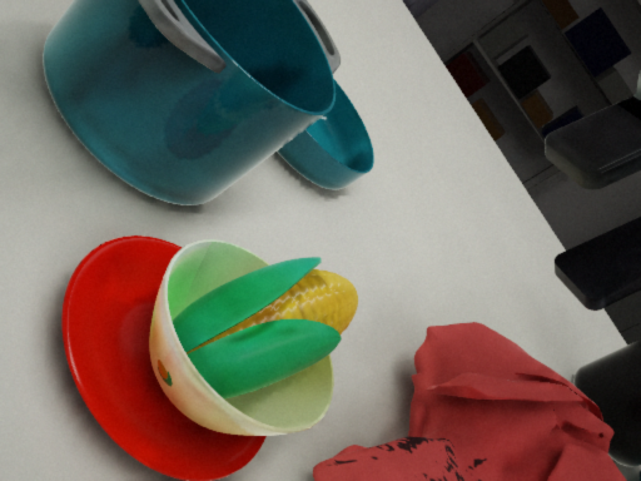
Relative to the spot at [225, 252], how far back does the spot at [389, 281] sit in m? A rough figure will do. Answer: 0.19 meters.
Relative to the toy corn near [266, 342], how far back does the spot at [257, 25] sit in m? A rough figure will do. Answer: 0.12 meters.
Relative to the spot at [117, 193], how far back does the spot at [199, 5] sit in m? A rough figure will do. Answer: 0.06 meters.
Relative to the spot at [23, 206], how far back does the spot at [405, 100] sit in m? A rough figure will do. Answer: 0.51 meters.
